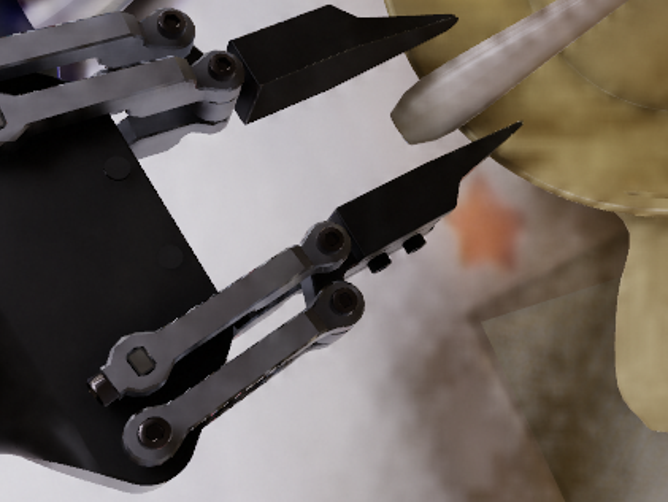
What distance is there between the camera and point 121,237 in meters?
0.192

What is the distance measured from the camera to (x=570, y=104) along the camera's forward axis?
0.871ft

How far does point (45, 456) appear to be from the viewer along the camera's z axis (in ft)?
0.595

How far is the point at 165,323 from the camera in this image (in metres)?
0.189

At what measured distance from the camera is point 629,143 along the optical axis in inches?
9.99

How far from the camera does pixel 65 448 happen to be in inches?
7.07

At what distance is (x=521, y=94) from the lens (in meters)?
0.262
